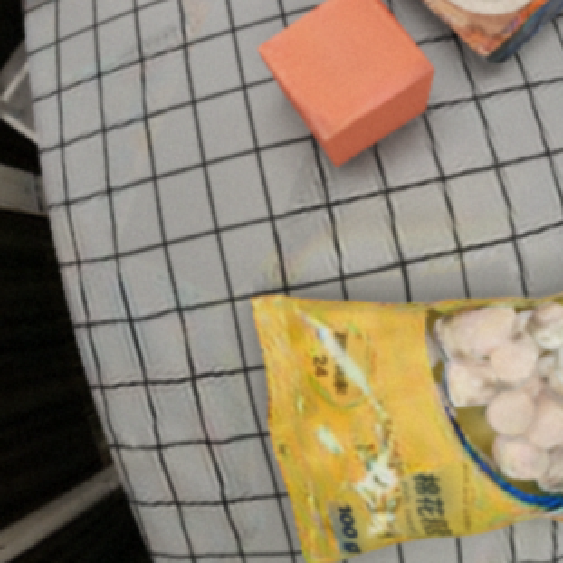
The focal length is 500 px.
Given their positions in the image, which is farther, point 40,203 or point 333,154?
point 40,203

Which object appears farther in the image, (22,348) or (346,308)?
(22,348)

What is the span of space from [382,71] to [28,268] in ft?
1.838

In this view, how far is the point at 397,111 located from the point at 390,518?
23.9 centimetres

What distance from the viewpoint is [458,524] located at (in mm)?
264

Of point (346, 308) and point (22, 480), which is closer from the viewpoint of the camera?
point (346, 308)

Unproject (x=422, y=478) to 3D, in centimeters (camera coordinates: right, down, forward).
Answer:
(7.8, 11.4, 26.3)

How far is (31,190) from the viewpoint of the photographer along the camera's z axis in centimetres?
61.7

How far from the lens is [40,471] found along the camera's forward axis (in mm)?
664

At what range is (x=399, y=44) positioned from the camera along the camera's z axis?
0.783 feet

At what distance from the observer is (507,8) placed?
0.254m

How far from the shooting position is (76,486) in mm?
758

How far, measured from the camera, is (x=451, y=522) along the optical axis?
26.4cm

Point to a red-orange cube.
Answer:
(335, 47)

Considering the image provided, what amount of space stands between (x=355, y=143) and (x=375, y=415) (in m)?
0.157

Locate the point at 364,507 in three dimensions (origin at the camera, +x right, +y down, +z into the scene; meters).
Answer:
(0.049, 0.137, 0.280)

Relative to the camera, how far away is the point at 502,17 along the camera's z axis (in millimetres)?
255

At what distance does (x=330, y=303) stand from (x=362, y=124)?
0.349 feet
